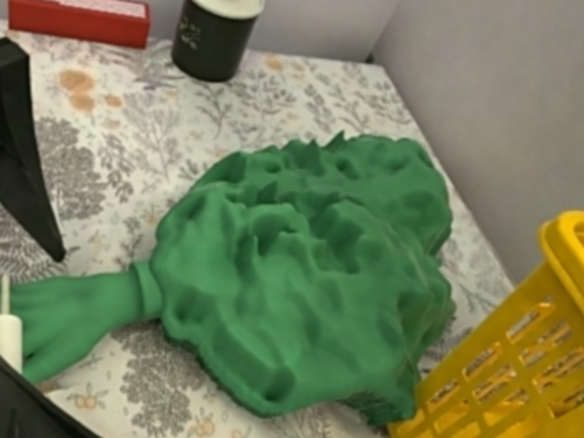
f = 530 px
From where this photo was taken, how far away is the green crumpled mass at x=351, y=234?
A. 14.5 cm B. 8.0 cm C. 48.1 cm D. 26.5 cm
=> C. 48.1 cm
I need to know: is the red box at x=130, y=19 nearer the camera than the bottle cap at x=6, y=332 is?
A. No B. Yes
=> A. No
At what distance from the camera does the black can at x=203, y=41 appear?
A. 117.0 cm B. 39.9 cm C. 200.5 cm D. 68.3 cm
=> D. 68.3 cm
What is the depth separation between point x=214, y=318 and point x=137, y=25, the farther of the two?
A. 27.6 cm B. 16.1 cm
=> A. 27.6 cm
Could you work out the distance between the bottle cap at x=6, y=332 and the black can at x=203, y=41?
A. 25.3 cm B. 119.1 cm C. 54.9 cm D. 11.7 cm
=> C. 54.9 cm
Guess how far point x=512, y=423 is from the lens.
A. 55.1 cm B. 24.0 cm C. 36.3 cm D. 83.5 cm
=> C. 36.3 cm
